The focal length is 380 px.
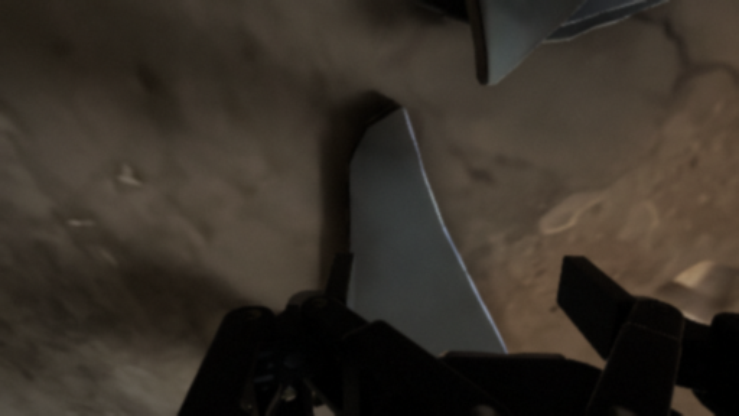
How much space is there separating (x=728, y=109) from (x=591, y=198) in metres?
0.085

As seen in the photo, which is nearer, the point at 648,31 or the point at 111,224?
the point at 648,31

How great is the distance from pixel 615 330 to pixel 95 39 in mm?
283

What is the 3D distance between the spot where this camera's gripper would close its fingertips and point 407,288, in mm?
89

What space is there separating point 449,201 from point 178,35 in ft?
0.613

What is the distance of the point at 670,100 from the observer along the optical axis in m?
0.216

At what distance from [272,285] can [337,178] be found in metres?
0.099

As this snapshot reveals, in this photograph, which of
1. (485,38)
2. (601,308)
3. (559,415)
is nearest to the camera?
(559,415)

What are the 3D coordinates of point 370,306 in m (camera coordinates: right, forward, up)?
(0.001, 0.260, -0.068)

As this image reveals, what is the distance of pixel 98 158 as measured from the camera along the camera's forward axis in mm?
243

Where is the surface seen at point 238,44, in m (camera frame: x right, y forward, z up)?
(-0.073, 0.212, 0.091)

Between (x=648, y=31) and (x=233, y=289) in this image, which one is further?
(x=233, y=289)

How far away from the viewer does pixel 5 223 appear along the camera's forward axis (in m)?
0.267

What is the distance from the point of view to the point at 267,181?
246mm

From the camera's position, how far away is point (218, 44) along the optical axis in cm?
21.2

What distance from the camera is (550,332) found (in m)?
0.292

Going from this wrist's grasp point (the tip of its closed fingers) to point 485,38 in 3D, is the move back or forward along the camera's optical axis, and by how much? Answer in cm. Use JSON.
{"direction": "back", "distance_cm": 2.1}

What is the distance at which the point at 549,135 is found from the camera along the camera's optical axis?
227mm

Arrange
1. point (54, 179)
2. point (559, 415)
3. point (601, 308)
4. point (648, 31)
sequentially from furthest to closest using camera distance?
point (54, 179) > point (648, 31) > point (601, 308) > point (559, 415)

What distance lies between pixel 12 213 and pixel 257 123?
0.190 meters

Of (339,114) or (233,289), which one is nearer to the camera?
(339,114)

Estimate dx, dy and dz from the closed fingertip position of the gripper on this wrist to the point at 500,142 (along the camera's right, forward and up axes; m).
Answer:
(0.042, 0.059, 0.064)

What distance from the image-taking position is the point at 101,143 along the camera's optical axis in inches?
9.42

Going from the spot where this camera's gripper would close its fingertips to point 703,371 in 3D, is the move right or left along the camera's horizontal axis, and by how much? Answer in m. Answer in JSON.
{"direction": "right", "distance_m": 0.057}

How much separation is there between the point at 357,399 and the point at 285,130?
0.174 m

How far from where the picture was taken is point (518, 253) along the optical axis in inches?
10.34

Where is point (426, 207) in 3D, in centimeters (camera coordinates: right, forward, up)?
(3.5, 23.0, 0.0)
